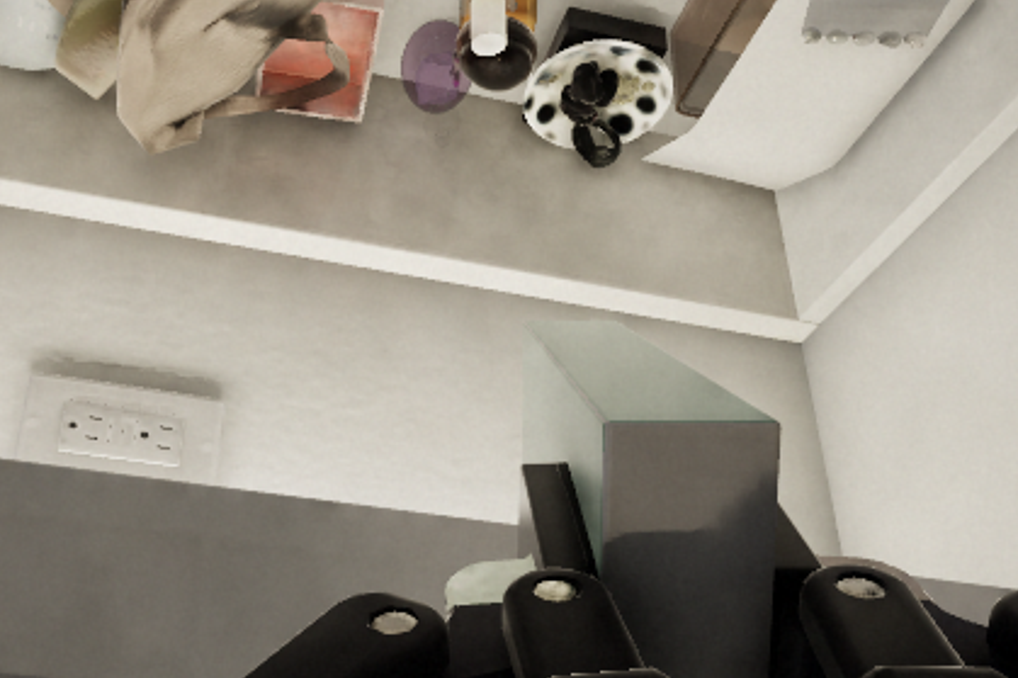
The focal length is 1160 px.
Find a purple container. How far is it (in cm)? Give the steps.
Location: (433, 47)
Edges: (423, 24), (449, 140)
Size in pixels = √((449 - 423)² + (140 - 24)²) = 119 px
True size ≈ 7.9 cm
Depth = focal length × true size / size in pixels = 1160 × 7.9 / 119 = 77.0 cm
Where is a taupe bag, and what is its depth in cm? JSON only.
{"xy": [173, 59], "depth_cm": 60.5}
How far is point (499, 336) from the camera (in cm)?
75.6
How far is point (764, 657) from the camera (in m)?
0.135
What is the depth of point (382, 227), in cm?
74.5
